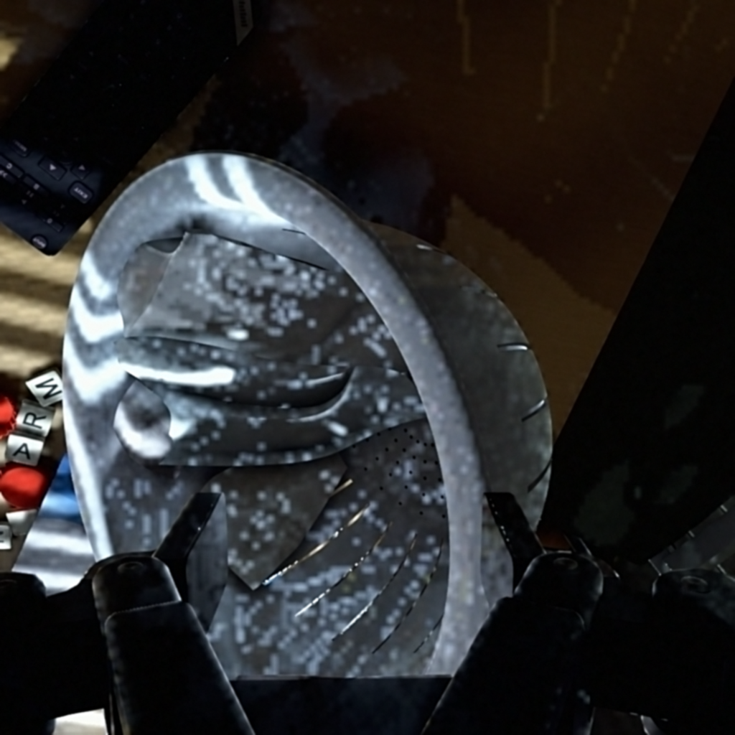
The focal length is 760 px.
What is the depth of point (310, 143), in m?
0.402
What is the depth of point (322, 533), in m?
0.448
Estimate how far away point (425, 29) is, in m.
0.386
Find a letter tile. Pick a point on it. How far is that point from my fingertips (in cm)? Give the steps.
Where the fingertips would meet: at (353, 525), depth ≈ 17.6 cm
Letter tile: at (26, 450), depth ≈ 44.3 cm
Forward = object depth − fingertip depth = 44.3 − 17.6 = 26.7 cm
Right of the fingertips ≈ -19.5 cm
Down from the fingertips ≈ 1.2 cm
Total distance = √(forward² + right² + down²) = √(26.7² + (-19.5)² + 1.2²) = 33.1 cm
